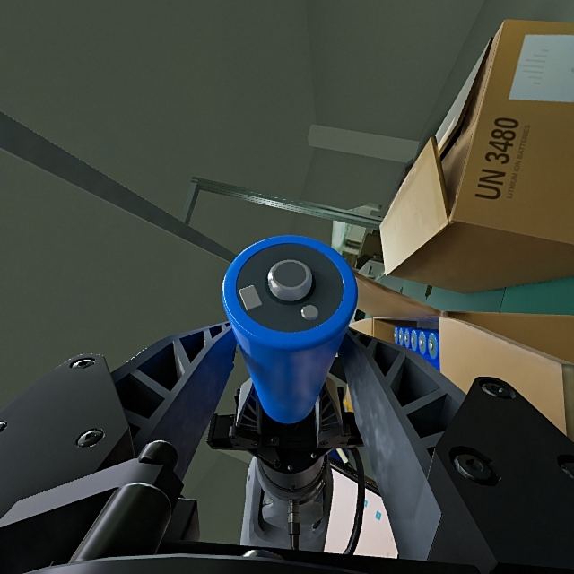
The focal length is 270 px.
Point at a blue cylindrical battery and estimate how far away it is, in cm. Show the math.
Location: (270, 294)
Opposite edges: (222, 298), (338, 348)
Size in pixels = √((338 − 222)² + (348 − 298)²) = 126 px
Real size ≈ 3.7 cm
Depth = focal length × real size ÷ size in pixels = 270 × 3.7 ÷ 126 = 7.9 cm
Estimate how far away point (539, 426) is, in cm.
4.6
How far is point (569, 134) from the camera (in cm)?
34.1
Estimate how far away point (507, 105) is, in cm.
35.9
